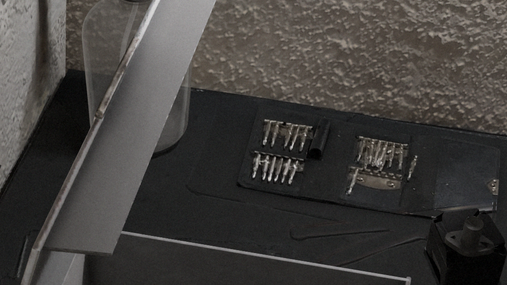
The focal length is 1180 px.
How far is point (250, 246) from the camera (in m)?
0.869
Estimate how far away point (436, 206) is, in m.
0.911
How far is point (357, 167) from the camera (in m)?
0.941
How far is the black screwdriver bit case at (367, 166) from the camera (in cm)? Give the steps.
Actual span ~ 20.3 cm
Opposite edges: (247, 145), (498, 189)
Span in pixels = sqrt((498 - 247)**2 + (189 - 145)**2) = 255 px
Distance = focal length * actual span / span in pixels = 1180 * 20.3 / 255 = 93.9 cm
